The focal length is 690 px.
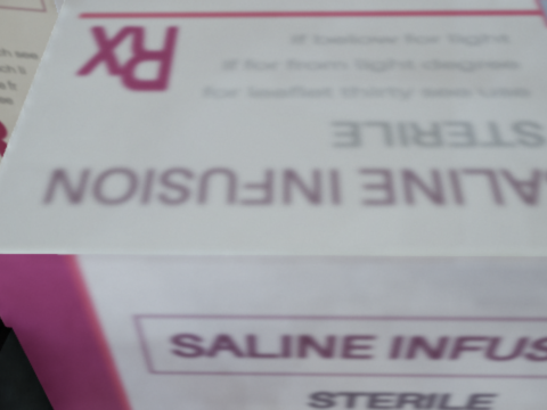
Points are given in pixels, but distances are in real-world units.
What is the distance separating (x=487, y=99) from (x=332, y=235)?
0.026m

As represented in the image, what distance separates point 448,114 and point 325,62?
0.62 inches

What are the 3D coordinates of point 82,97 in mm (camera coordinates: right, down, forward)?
(-21, -12, 76)

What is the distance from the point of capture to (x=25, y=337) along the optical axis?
72 mm

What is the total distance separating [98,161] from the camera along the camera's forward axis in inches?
2.73

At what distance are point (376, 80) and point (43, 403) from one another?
0.054 meters

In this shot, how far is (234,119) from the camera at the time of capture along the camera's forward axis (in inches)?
2.89

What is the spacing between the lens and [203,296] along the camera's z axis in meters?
0.066

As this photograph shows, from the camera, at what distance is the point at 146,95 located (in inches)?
3.00

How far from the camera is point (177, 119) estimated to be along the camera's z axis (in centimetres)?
7.3

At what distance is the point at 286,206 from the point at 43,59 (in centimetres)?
3.7

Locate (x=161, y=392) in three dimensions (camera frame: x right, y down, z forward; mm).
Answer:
(-13, 22, 81)

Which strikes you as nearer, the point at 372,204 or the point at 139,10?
the point at 372,204

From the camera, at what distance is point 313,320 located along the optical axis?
0.069 m

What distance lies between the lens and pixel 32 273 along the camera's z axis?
0.063 m

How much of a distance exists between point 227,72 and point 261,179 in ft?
0.058

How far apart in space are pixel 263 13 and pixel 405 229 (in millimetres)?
38

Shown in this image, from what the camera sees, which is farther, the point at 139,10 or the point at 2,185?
the point at 139,10

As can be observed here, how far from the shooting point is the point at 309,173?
0.068 m

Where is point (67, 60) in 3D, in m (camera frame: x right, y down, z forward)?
(-0.024, -0.017, 0.081)
